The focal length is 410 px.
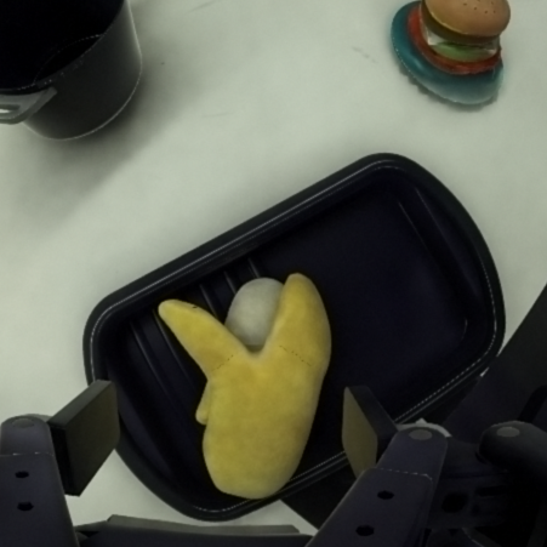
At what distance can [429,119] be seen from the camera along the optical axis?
0.888 ft

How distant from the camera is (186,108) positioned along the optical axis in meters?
0.265

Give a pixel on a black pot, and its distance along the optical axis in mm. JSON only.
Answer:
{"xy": [55, 57], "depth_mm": 263}

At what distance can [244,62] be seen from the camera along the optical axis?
27.0 cm

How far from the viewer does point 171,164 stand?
0.855 ft

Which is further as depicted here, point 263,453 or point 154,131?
point 154,131

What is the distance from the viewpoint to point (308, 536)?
5.2 centimetres

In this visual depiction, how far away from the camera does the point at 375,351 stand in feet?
0.824

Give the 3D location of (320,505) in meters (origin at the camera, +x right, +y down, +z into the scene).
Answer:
(0.032, 0.157, 0.243)

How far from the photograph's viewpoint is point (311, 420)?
0.201 meters

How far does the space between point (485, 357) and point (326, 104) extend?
20.1cm

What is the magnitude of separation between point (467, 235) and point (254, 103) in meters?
0.170

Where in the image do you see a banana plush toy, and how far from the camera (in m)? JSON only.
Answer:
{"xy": [278, 331], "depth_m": 0.197}

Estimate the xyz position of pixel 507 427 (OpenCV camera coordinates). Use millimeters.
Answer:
(50, 35, 74)

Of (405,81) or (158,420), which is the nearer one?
(158,420)

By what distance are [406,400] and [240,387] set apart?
0.343 feet

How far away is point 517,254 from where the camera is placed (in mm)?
263

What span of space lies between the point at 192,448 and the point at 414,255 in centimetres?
19.0

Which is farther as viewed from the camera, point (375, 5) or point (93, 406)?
point (375, 5)
